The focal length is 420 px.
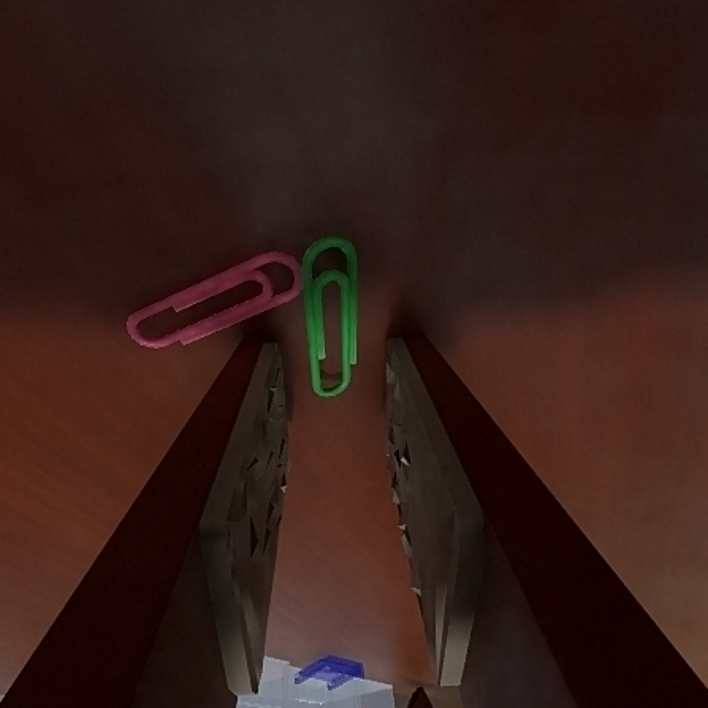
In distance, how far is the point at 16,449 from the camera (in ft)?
0.261

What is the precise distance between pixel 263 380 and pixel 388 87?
0.118ft

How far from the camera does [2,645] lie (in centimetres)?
15.5

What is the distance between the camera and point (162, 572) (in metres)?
0.026

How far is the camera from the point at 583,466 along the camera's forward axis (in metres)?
0.096

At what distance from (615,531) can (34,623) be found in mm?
193

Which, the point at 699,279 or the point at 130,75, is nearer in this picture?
the point at 130,75

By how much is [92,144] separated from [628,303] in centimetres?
7.6

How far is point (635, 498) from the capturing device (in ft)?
0.351

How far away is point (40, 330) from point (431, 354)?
0.058 meters

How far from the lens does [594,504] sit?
108 mm

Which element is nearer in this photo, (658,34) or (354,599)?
(658,34)

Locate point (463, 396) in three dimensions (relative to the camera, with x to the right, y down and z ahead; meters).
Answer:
(0.012, 0.005, 0.047)

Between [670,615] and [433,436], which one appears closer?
[433,436]

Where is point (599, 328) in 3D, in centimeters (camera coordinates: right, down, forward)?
(4.0, -0.4, 6.9)

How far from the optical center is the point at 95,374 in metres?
0.068

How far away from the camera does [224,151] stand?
0.158 feet
